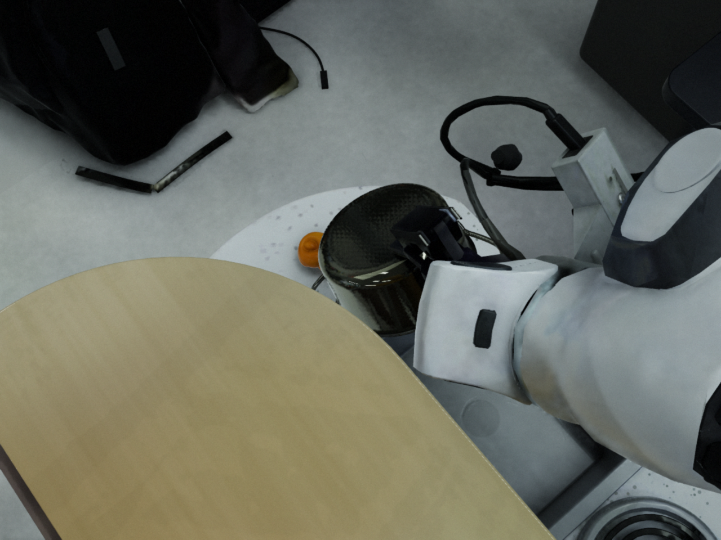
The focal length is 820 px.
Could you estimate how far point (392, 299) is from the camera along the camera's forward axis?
0.640 metres

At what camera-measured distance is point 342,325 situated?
356 millimetres

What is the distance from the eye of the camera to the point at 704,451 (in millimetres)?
329

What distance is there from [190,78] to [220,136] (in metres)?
0.127

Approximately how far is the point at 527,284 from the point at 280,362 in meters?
0.157

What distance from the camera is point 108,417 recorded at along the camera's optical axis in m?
0.345

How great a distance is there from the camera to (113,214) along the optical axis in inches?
57.93

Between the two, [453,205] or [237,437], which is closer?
[237,437]

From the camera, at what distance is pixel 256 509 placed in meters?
0.331

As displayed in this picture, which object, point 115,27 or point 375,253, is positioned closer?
point 375,253

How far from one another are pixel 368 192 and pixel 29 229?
3.174 ft

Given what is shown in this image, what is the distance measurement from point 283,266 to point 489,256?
1.075 feet

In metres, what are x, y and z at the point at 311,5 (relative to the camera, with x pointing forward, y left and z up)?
(1.615, 0.097, 0.521)

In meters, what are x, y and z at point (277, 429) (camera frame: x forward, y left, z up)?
(0.341, 0.035, -0.066)

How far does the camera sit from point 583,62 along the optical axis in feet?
5.089

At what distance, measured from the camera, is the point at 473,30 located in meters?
1.584

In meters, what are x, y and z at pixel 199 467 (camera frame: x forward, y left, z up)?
(0.337, 0.066, -0.081)

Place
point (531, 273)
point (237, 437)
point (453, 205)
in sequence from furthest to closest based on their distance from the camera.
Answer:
point (453, 205)
point (531, 273)
point (237, 437)

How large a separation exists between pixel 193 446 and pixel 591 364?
0.182 meters

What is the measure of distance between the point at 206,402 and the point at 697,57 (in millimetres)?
580

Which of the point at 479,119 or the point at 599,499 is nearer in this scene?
the point at 599,499

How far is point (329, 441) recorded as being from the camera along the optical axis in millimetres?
339

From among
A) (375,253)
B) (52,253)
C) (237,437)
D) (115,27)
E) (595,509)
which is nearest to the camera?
(237,437)
